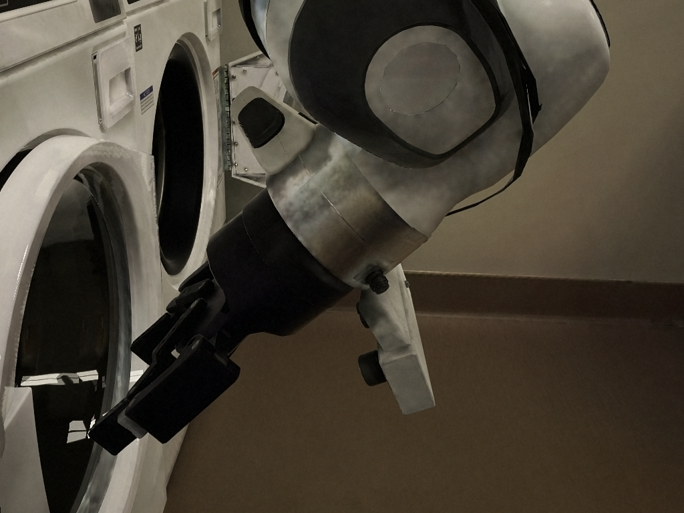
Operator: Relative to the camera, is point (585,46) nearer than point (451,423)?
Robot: yes
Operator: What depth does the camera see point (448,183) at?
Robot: 0.362 meters
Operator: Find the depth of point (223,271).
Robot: 0.391 meters
